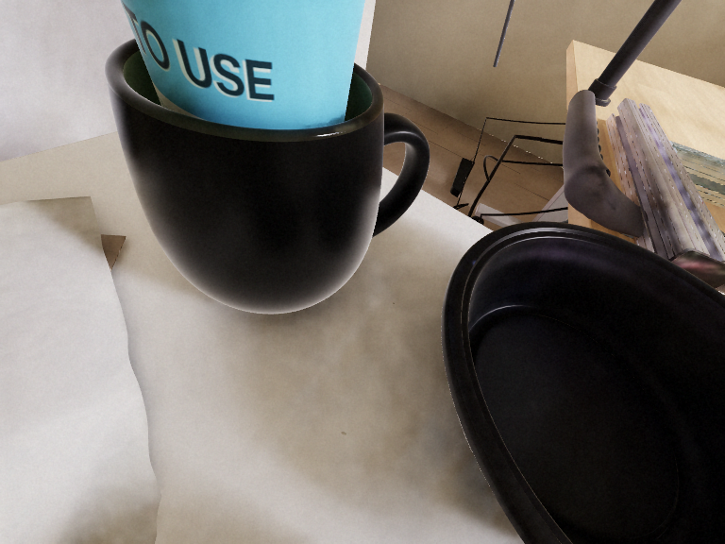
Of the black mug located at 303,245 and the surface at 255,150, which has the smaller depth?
The surface at 255,150 sits closer.
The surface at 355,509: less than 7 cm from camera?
No
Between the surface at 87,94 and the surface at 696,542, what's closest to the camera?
The surface at 696,542 sits closer.
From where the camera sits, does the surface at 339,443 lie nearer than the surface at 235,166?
No
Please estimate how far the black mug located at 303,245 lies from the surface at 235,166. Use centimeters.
Roughly 3.3 cm in a straight line.
